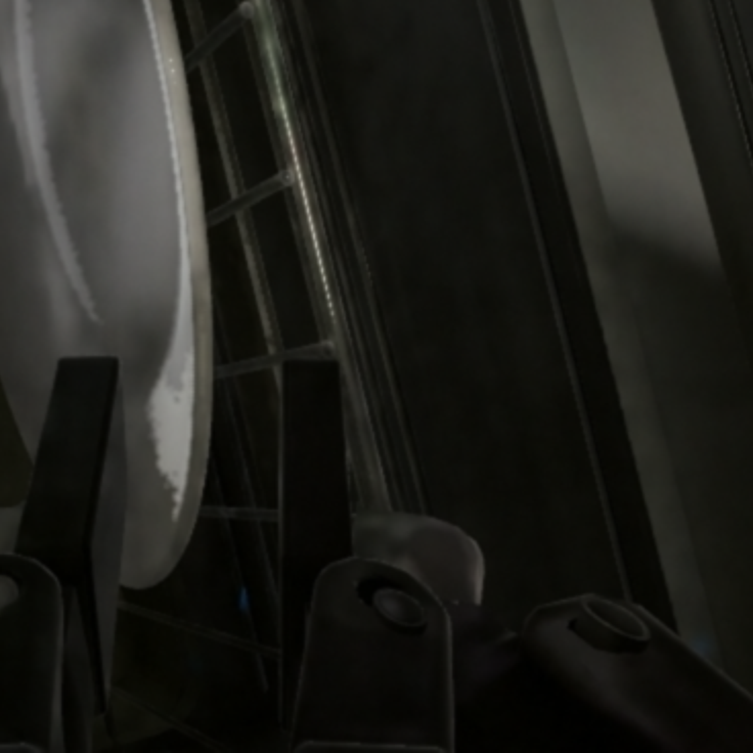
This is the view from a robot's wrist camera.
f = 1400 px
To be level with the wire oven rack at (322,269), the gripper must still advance 3 centimeters.
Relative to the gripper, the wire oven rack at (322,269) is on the right.
